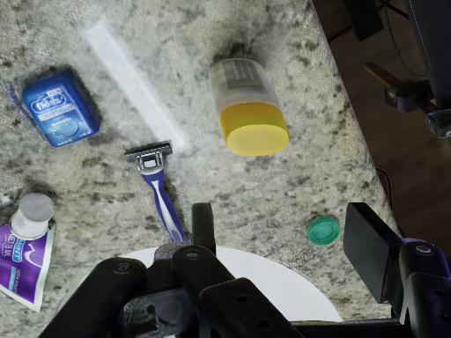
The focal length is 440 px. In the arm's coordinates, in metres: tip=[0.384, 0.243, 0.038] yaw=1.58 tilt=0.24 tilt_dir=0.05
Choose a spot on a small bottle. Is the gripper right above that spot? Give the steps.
Small bottle: pixel (251, 78)
Where the gripper would land: (252, 133)
Offset right in the image: about 0.008 m
Offset up in the image: about 0.005 m
Image right, in the arm's axes = (cos(yaw), sin(yaw)) = (cos(1.58), sin(1.58)) = (-0.009, 1.000)
Image up, in the arm's axes = (-sin(yaw), cos(yaw)) = (-1.000, -0.009)
Move = offset right * image right + offset up * image up = 0.008 * (-0.009, 1.000) + 0.005 * (-1.000, -0.009) = (-0.005, 0.008) m
Target = tip + move = (0.384, 0.243) + (-0.005, 0.008) = (0.379, 0.251) m
Distance to move = sqrt((-0.005)^2 + 0.008^2) = 0.009 m
Lined up (within 0.02 m)? 0.009 < 0.02, so yes
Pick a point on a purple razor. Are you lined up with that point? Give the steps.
Purple razor: pixel (161, 203)
Where the gripper would land: (252, 133)
Offset right in the image: about -0.057 m
Offset up in the image: about -0.118 m
Image right, in the arm's axes = (cos(yaw), sin(yaw)) = (cos(1.58), sin(1.58)) = (-0.009, 1.000)
Image up, in the arm's axes = (-sin(yaw), cos(yaw)) = (-1.000, -0.009)
Move = offset right * image right + offset up * image up = -0.057 * (-0.009, 1.000) + (-0.118) * (-1.000, -0.009) = (0.119, -0.056) m
Target = tip + move = (0.384, 0.243) + (0.119, -0.056) = (0.503, 0.187) m
Distance to move = sqrt(0.119^2 + (-0.056)^2) = 0.132 m
Lined up (within 0.02 m)? 0.132 >= 0.02, so no
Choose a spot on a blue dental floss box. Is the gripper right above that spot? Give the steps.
Blue dental floss box: pixel (67, 103)
Where the gripper would land: (252, 133)
Offset right in the image: about -0.121 m
Offset up in the image: about -0.027 m, ignoring height (the point only appears above the landing spot because of the viewpoint)
Image right, in the arm's axes = (cos(yaw), sin(yaw)) = (cos(1.58), sin(1.58)) = (-0.009, 1.000)
Image up, in the arm's axes = (-sin(yaw), cos(yaw)) = (-1.000, -0.009)
Move = offset right * image right + offset up * image up = -0.121 * (-0.009, 1.000) + (-0.027) * (-1.000, -0.009) = (0.028, -0.121) m
Target = tip + move = (0.384, 0.243) + (0.028, -0.121) = (0.412, 0.122) m
Distance to move = sqrt(0.028^2 + (-0.121)^2) = 0.124 m
Lined up (within 0.02 m)? 0.124 >= 0.02, so no
